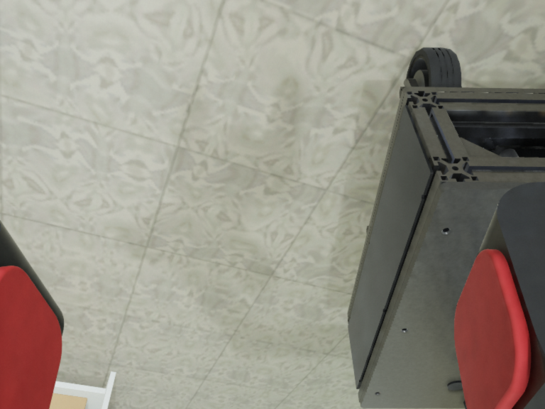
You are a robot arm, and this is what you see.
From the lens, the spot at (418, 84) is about 74cm away.
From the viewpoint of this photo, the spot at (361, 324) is 79cm away.
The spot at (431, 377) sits 72cm from the camera.
